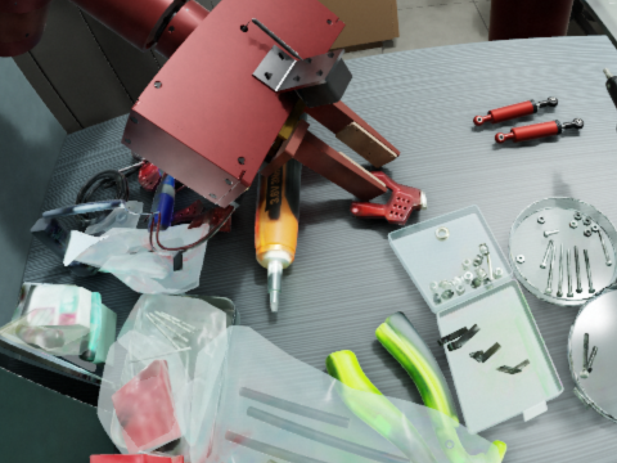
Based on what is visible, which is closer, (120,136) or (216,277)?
(216,277)

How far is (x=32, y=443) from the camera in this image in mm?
200

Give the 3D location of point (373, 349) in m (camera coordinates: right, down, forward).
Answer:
(0.036, 0.067, 0.258)

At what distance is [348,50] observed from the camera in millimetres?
1582

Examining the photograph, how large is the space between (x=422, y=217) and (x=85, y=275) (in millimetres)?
262

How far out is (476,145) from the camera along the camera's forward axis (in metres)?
0.316

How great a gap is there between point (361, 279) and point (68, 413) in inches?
7.73

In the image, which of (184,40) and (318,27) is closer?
(184,40)

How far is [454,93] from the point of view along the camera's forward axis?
349 millimetres

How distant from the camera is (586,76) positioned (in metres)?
0.330

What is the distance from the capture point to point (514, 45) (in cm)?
36.7

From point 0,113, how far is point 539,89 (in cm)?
46.9

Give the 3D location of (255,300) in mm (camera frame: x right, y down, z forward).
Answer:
(-35, 43, 295)

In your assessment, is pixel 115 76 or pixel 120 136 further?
pixel 115 76

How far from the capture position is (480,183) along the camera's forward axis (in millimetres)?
298

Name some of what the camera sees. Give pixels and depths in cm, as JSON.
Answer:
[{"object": "red forked bracket", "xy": [405, 199], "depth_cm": 28.9}, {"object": "green handled pliers", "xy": [426, 381], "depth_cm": 22.6}]

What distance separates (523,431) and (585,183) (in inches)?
6.95

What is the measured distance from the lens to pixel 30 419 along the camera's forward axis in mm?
203
